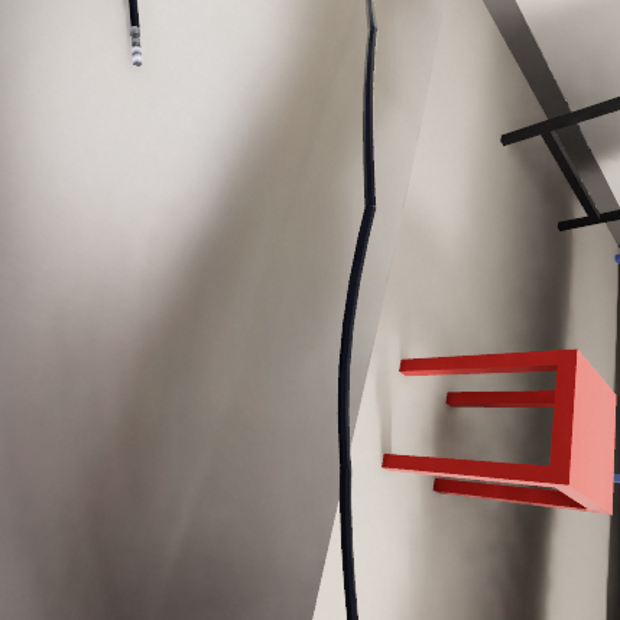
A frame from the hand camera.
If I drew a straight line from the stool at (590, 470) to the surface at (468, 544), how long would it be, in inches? 24.1
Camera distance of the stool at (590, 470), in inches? 46.3
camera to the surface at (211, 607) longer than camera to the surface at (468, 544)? No
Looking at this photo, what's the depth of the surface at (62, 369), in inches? 4.0
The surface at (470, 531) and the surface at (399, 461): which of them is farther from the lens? surface at (470, 531)
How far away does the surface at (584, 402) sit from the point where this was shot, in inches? 46.8
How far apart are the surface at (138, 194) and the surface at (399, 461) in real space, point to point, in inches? 52.0
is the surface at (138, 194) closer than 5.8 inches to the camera Yes
